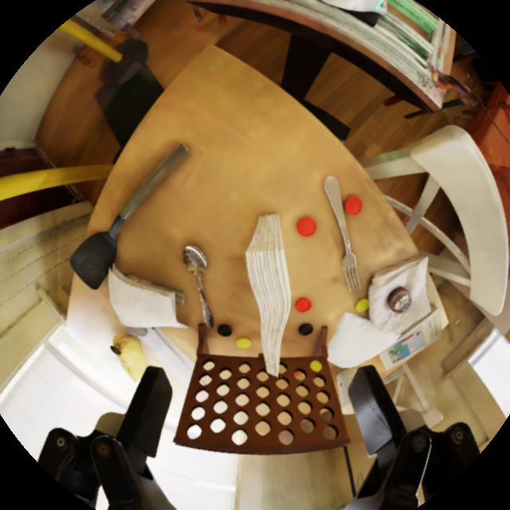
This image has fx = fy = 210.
[request] Estimate how much forward motion is left before the fingertips come level with the chair seen at x=485, y=232. [cm]
[reply] About 12 centimeters.
[request] how much do we shift the wrist sideways to center the fingers on the chair seen at x=485, y=232
[cm]
[reply] Right 38 centimeters.
[request] Left of the end effector or right of it, where's the white napkin seen at x=131, y=298?
[reply] Left.
[request] In the direction the gripper is pointing, how far off is the brown game rack seen at x=269, y=441 (cm)?
[reply] About 4 centimeters.
